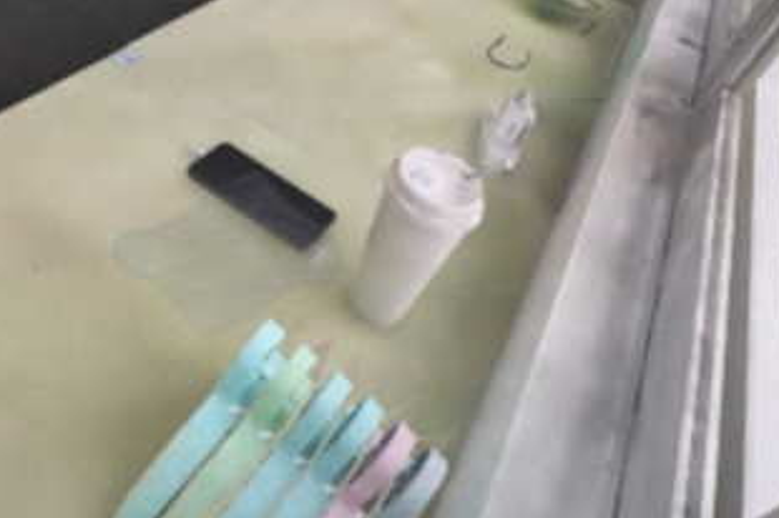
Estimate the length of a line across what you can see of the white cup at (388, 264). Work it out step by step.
Actual span ≈ 6.7 cm
Opposite edges: (362, 251), (426, 283)
Span in pixels = √((426 - 362)² + (283 - 251)²) = 72 px
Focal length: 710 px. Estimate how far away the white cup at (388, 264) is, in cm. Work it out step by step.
Distance = focal length × actual span / span in pixels = 710 × 6.7 / 72 = 66.1 cm
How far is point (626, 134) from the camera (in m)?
0.85
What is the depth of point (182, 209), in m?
0.76
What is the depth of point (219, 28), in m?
1.05
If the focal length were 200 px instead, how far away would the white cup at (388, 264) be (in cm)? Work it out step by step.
Distance = focal length × actual span / span in pixels = 200 × 6.7 / 72 = 18.6 cm
